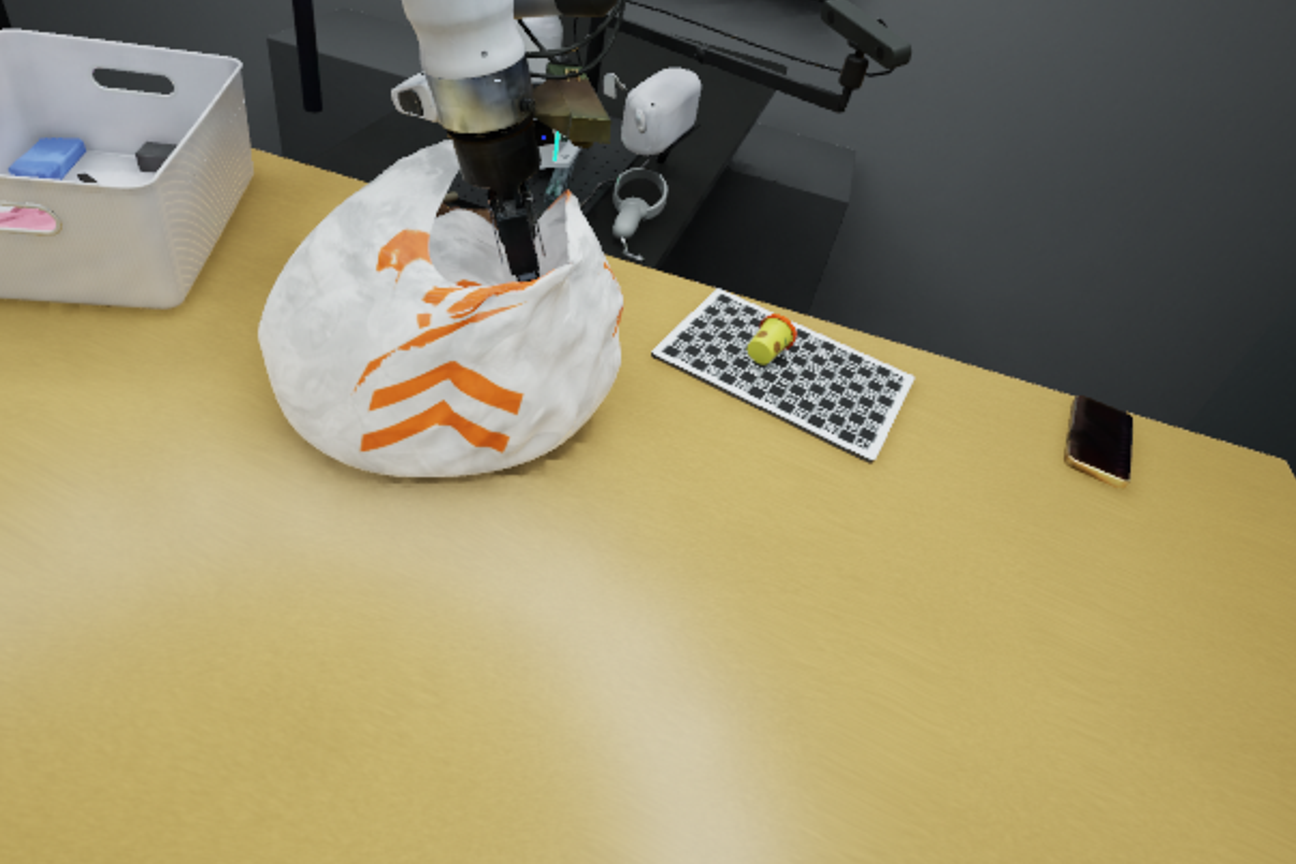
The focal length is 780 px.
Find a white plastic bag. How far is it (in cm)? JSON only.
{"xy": [497, 385], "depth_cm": 71.3}
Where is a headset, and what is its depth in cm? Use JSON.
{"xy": [667, 121], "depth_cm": 120.1}
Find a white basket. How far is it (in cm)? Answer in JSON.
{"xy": [127, 226], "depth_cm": 80.7}
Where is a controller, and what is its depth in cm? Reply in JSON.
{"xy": [628, 213], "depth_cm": 127.2}
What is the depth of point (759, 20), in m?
2.38
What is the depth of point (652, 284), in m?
1.12
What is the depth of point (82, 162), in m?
1.08
